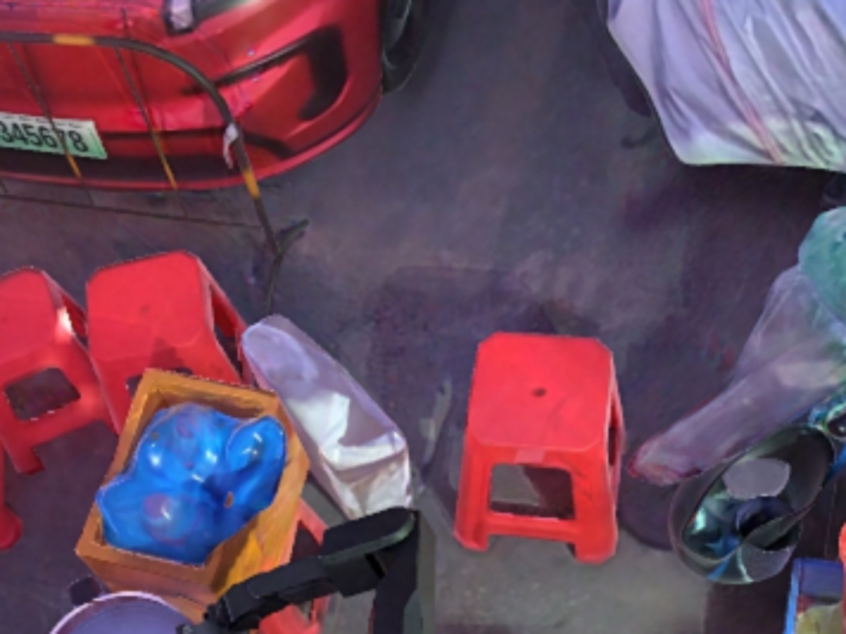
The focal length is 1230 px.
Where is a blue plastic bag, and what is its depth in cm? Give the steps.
Location: (186, 452)
Opposite edges: (123, 469), (272, 499)
Span in the image = √((272 − 123)² + (499 − 469)²) = 152 px
Actual span ≈ 30.9 cm
Depth = focal length × actual span / span in the image = 1230 × 30.9 / 152 = 250.0 cm
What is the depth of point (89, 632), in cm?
236.8
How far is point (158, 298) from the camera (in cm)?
307.0
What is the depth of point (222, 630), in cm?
220.3
